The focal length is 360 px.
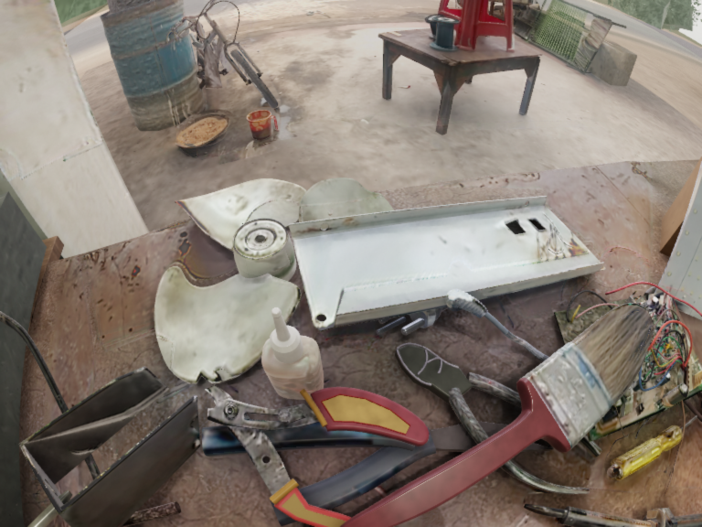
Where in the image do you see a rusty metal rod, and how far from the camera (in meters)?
[150, 514], 0.166 meters

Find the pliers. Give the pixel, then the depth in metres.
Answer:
(420, 356), 0.239 metres

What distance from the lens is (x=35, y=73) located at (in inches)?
12.21

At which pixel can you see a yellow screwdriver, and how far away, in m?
(626, 461), 0.175 m

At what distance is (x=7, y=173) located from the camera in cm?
26.8

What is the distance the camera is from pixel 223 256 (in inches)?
12.26

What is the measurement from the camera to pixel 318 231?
0.921 ft

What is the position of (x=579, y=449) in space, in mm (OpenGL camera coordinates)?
(165, -134, -200)

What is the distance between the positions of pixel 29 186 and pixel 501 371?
0.54m

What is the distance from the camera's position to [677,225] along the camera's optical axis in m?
0.29

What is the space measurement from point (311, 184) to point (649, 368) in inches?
63.79

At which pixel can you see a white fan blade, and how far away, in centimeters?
(239, 317), 25.0 centimeters

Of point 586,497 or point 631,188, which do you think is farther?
point 631,188

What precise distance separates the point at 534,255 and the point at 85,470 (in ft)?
1.30

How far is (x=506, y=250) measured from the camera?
0.29 metres

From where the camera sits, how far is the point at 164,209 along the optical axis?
1.61m

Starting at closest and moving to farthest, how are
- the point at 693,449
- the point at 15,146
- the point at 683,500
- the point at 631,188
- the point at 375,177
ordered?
1. the point at 683,500
2. the point at 693,449
3. the point at 15,146
4. the point at 631,188
5. the point at 375,177

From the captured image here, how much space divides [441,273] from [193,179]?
1.80 meters

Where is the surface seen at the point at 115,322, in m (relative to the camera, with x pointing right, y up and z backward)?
(-0.203, -0.051, -0.264)

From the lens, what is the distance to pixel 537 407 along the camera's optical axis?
18.5 cm

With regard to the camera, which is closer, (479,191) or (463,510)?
(463,510)

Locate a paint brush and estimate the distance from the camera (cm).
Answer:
(605, 357), 19.9 cm
